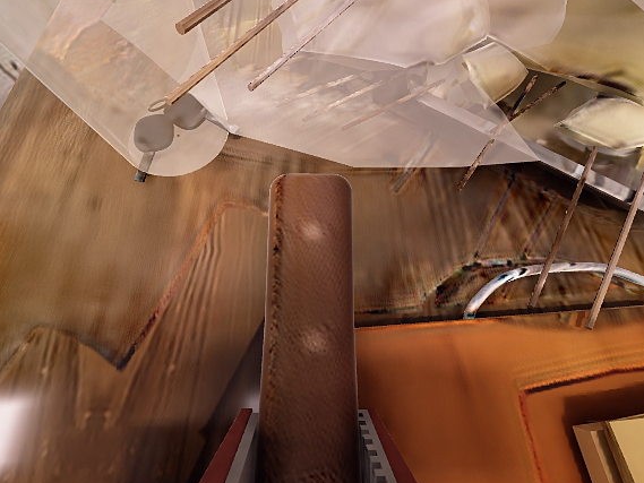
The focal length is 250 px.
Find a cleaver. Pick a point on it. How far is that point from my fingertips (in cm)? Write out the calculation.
Where the fingertips would meet: at (308, 438), depth ≈ 8.3 cm
Cleaver: at (292, 428), depth ≈ 7.2 cm
Forward = object depth - fingertip depth = 7.2 - 8.3 = -1.1 cm
Right of the fingertips ≈ -0.4 cm
Down from the fingertips ≈ -1.1 cm
Straight-line distance = sqrt(forward^2 + right^2 + down^2) = sqrt((-1.1)^2 + (-0.4)^2 + (-1.1)^2) = 1.6 cm
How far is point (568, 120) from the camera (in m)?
0.16
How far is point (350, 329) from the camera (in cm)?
8.3
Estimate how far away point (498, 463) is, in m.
0.10
